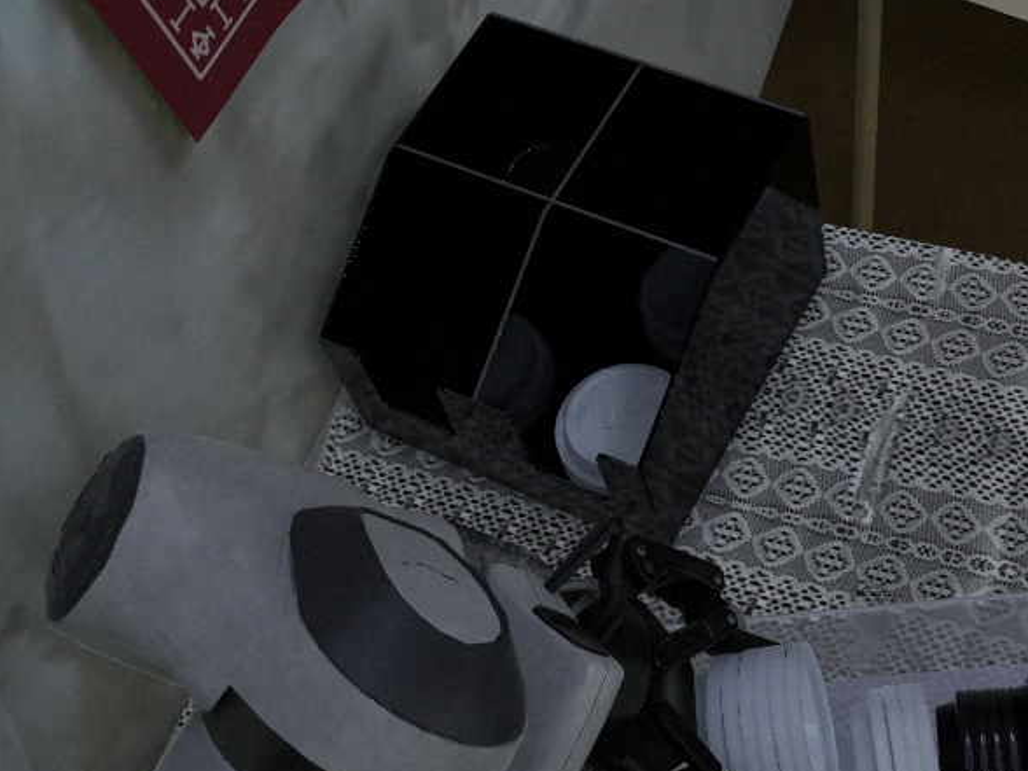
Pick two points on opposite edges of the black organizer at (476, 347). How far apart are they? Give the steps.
True size ≈ 25.1 cm
Edges: (492, 480), (668, 70)
Size in pixels = √((668 - 492)² + (480 - 70)²) = 446 px
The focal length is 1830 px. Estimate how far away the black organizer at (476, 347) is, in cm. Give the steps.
Distance = focal length · true size / size in pixels = 1830 · 25.1 / 446 = 103.0 cm
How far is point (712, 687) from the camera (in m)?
0.804
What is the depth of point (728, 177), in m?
1.065
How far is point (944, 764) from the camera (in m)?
0.860
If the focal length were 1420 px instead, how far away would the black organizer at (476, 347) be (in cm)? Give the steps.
Distance = focal length · true size / size in pixels = 1420 · 25.1 / 446 = 79.9 cm
